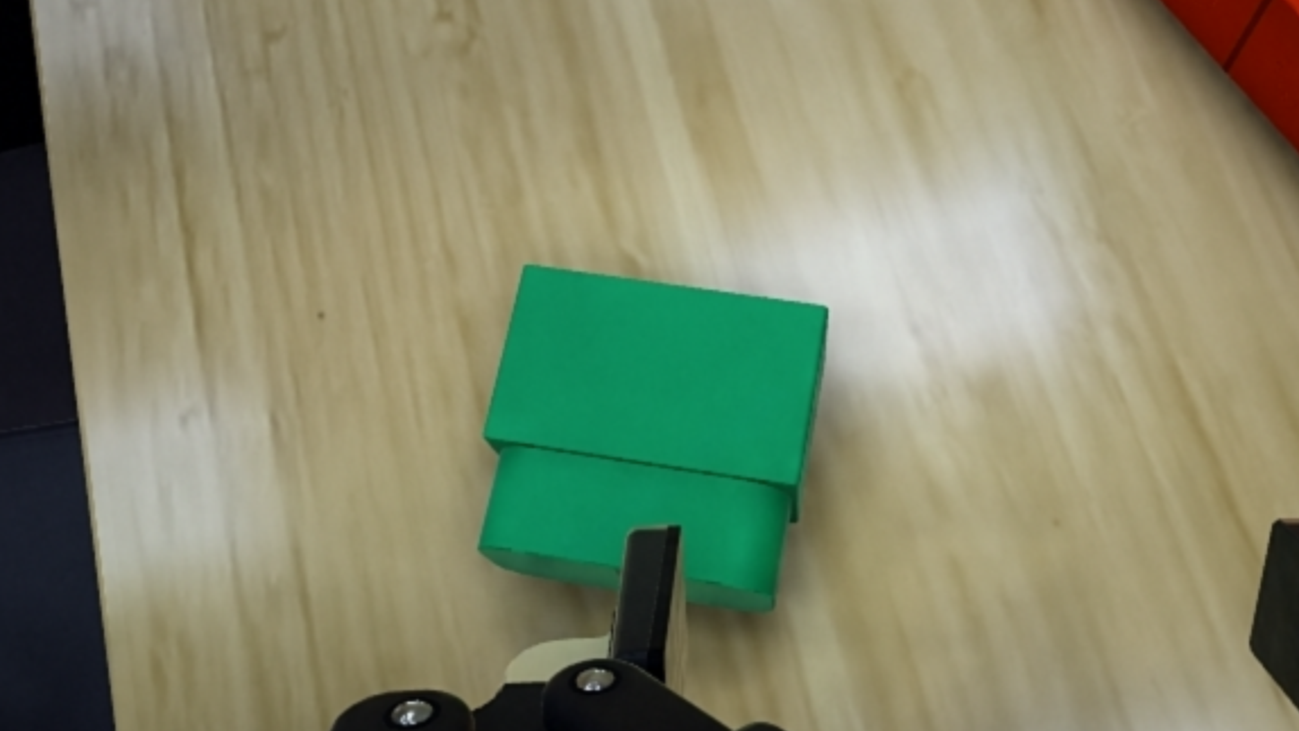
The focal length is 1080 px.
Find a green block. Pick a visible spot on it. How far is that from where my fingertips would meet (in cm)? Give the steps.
Where the fingertips would meet: pixel (958, 550), depth ~ 17.3 cm
Green block: pixel (707, 372), depth ~ 21.1 cm
Forward = object depth - fingertip depth = 21.1 - 17.3 = 3.8 cm
Right of the fingertips ~ -4.2 cm
Down from the fingertips ~ -3.4 cm
Straight-line distance = sqrt(forward**2 + right**2 + down**2) = sqrt(3.8**2 + (-4.2)**2 + (-3.4)**2) = 6.6 cm
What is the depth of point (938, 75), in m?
0.26
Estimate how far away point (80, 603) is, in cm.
32.5
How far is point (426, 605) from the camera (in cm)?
23.4
